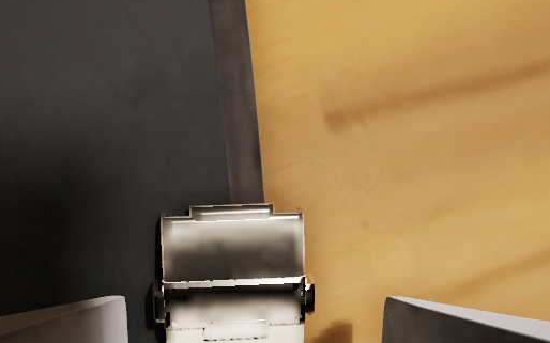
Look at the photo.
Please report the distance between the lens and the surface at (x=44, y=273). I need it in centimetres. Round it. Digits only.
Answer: 10
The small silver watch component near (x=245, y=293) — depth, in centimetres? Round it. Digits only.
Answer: 10
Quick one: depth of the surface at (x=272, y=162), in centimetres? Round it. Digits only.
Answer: 11
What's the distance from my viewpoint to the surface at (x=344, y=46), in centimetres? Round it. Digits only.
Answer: 10
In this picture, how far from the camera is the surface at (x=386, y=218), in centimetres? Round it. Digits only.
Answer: 11
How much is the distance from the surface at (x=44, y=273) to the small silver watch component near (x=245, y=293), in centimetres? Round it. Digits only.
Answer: 3
